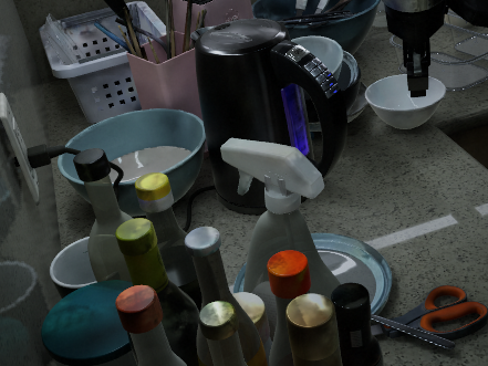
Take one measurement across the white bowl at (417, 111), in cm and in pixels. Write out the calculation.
Actual span ~ 11.4 cm
Edges: (367, 101), (441, 101)
Span in the image = 441 - 367 = 74 px
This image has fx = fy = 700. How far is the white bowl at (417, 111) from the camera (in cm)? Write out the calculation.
Depth = focal length * actual span / span in the image = 700 * 11.4 / 74 = 107.8 cm
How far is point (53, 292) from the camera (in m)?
0.809
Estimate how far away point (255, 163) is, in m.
0.593
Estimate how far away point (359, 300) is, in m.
0.589
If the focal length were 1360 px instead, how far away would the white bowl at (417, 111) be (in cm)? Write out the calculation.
Depth = focal length * actual span / span in the image = 1360 * 11.4 / 74 = 209.5 cm
